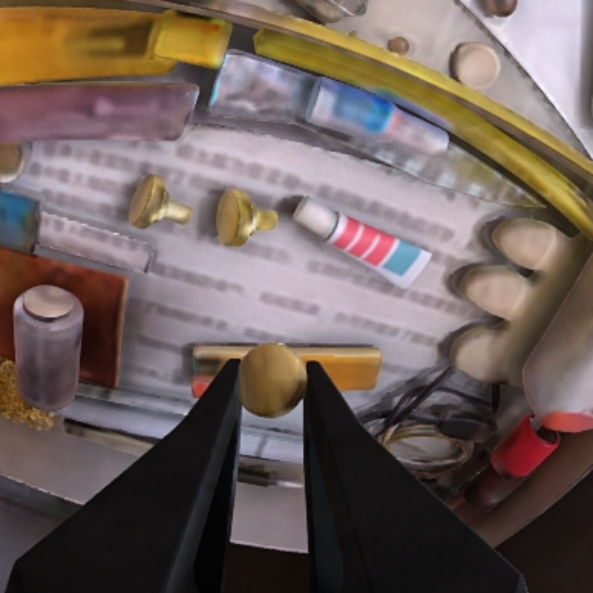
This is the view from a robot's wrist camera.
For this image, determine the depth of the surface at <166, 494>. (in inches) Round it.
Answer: 2
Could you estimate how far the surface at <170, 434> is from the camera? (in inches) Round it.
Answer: 3
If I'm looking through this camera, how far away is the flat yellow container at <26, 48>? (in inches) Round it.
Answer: 4
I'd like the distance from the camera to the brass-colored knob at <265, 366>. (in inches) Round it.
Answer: 4
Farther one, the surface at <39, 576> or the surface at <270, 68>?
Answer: surface at <270, 68>
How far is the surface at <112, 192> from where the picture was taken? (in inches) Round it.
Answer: 5
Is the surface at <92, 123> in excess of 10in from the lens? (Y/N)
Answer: N
